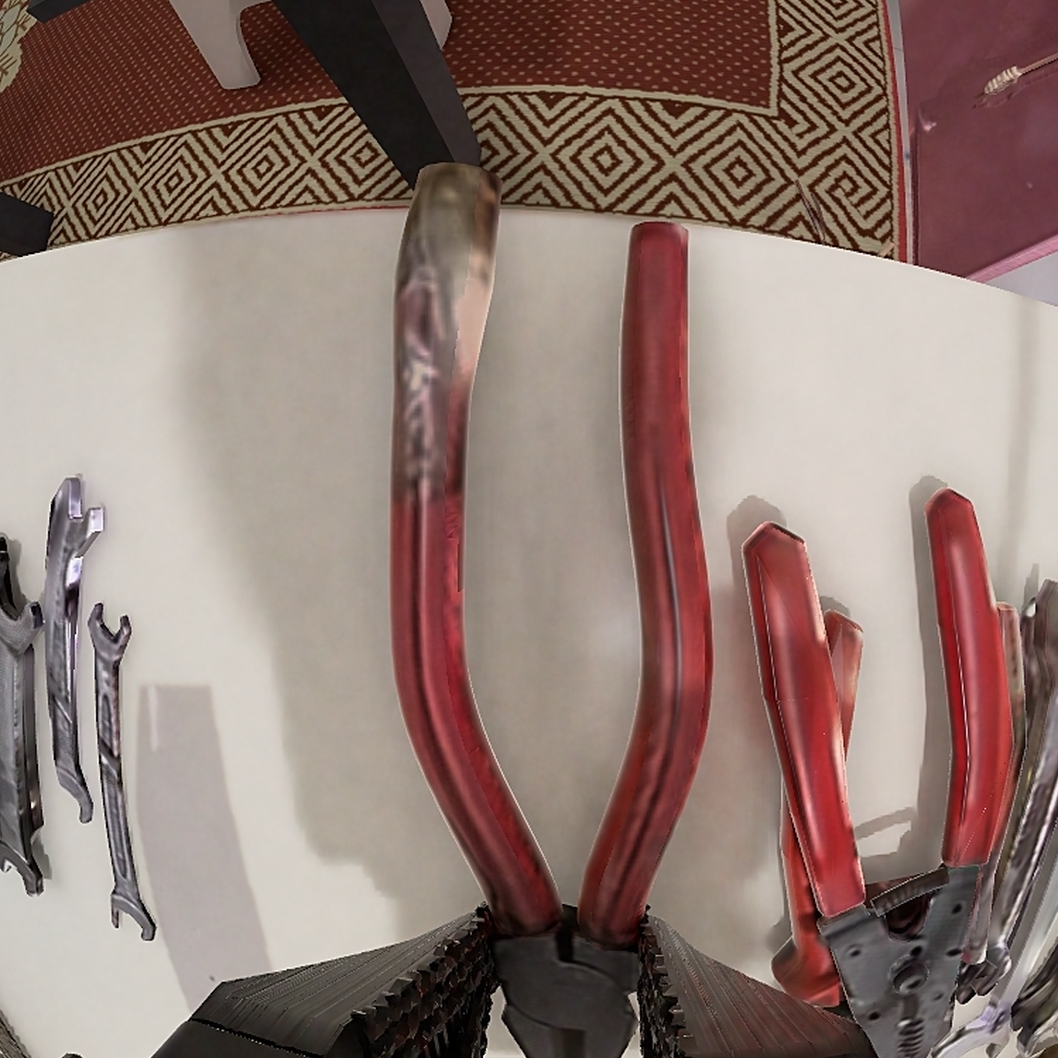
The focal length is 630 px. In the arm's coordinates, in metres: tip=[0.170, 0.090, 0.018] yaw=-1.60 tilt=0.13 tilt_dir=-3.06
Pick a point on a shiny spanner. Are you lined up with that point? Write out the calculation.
Shiny spanner: pixel (1021, 856)
Spot straight below the gripper: (572, 887)
Error right in the image ≈ 0.118 m
Error up in the image ≈ 0.001 m
Image right, in the arm's axes = (cos(yaw), sin(yaw)) = (cos(-1.60), sin(-1.60)) = (-0.029, -1.000)
Image up, in the arm's axes = (-sin(yaw), cos(yaw)) = (1.000, -0.029)
Move = error right × image right + error up × image up = 0.118 × (-0.029, -1.000) + 0.001 × (1.000, -0.029) = (-0.002, -0.118) m
Goal = tip + move = (0.170, 0.090) + (-0.002, -0.118) = (0.168, -0.028) m
Length of the move = √((-0.002)² + (-0.118)²) = 0.118 m
Lined up (within 0.02 m)? 0.118 ≥ 0.02, so no
